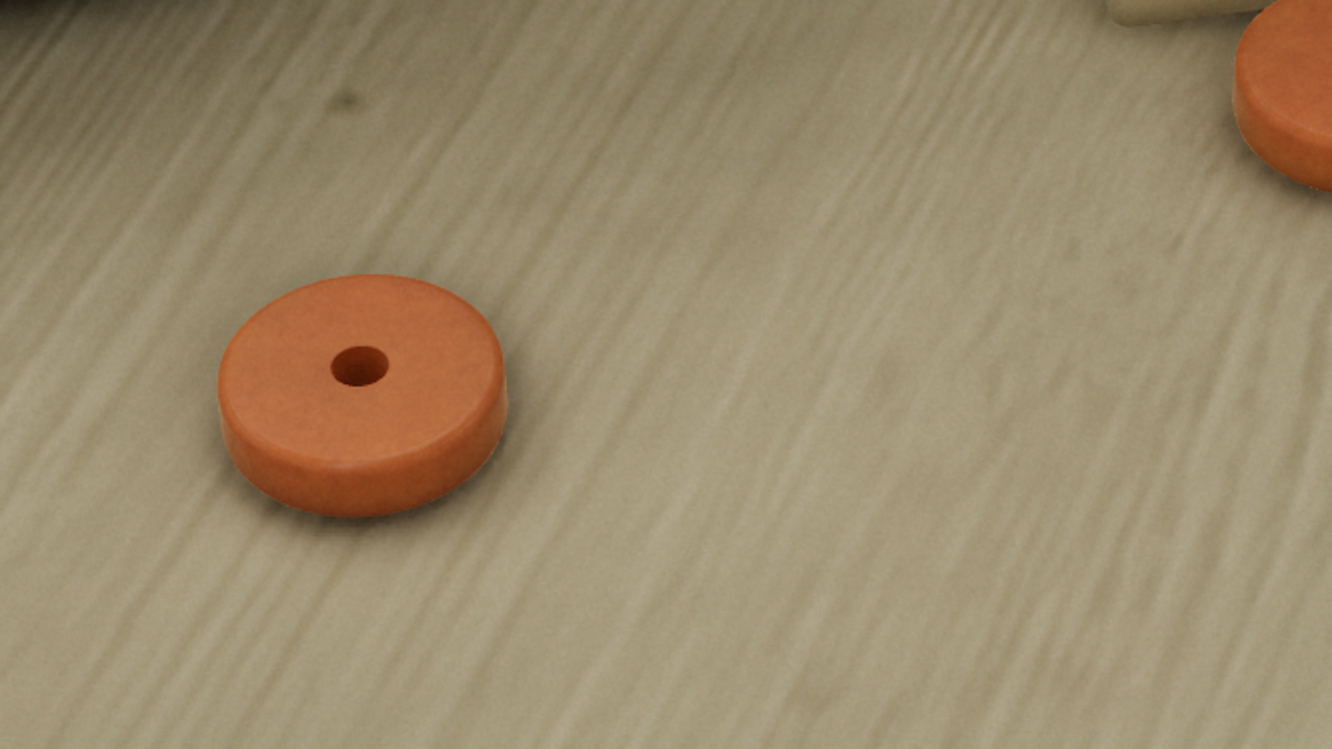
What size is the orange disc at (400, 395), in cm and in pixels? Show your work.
Actual size ~ 3.7 cm
Endpoints: (216, 395), (506, 395)
Size in the image = 506 - 216 = 290 px
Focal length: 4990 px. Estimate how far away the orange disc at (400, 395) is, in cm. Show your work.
Depth = focal length * actual size / size in the image = 4990 * 3.7 / 290 = 63.7 cm
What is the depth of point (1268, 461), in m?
0.652
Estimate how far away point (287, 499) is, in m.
0.642
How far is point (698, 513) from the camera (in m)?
0.644
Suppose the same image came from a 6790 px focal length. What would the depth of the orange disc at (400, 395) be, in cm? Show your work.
Depth = focal length * actual size / size in the image = 6790 * 3.7 / 290 = 86.6 cm
